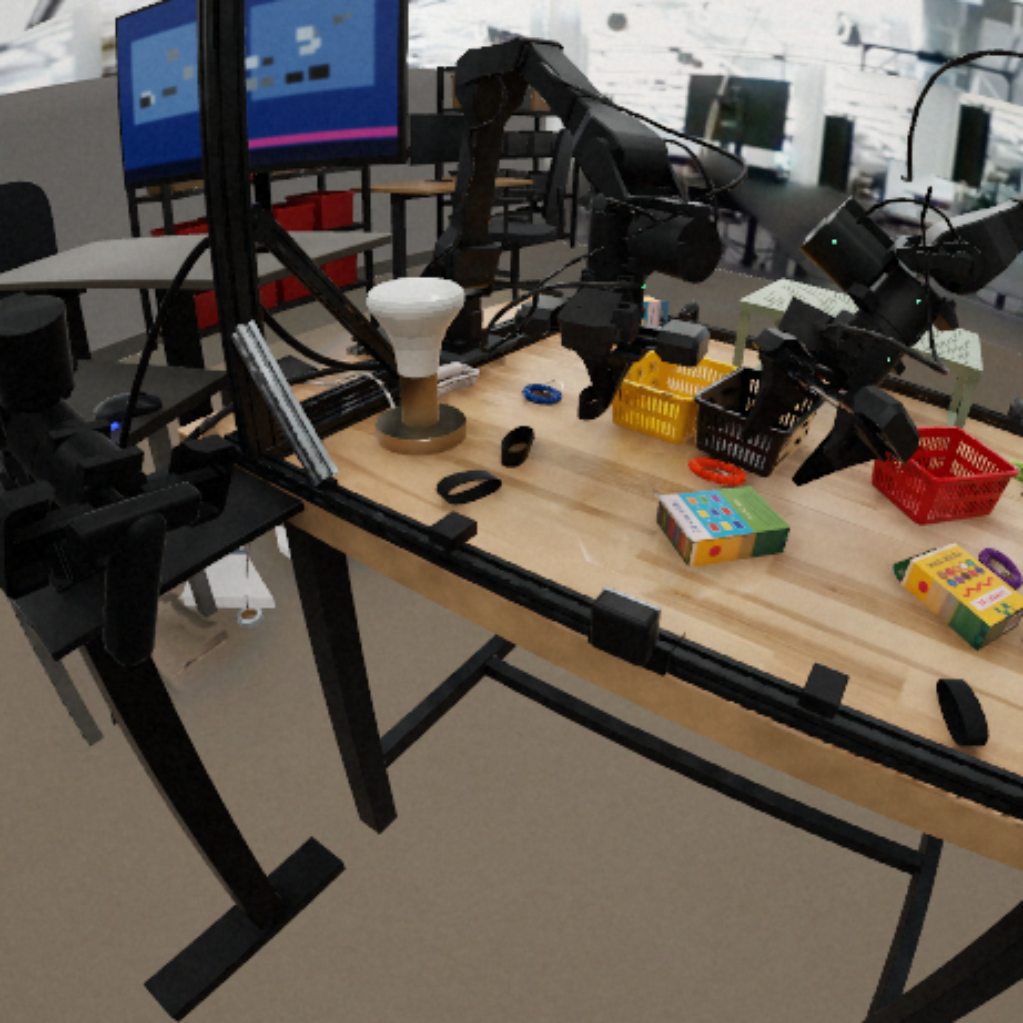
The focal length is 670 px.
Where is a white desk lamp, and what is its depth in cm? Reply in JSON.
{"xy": [418, 309], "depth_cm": 59.9}
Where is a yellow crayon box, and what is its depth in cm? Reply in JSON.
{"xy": [979, 595], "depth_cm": 46.2}
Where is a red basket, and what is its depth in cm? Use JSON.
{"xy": [930, 502], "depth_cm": 57.8}
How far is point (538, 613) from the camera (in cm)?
48.1
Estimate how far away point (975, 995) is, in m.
0.447
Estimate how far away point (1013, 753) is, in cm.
35.8
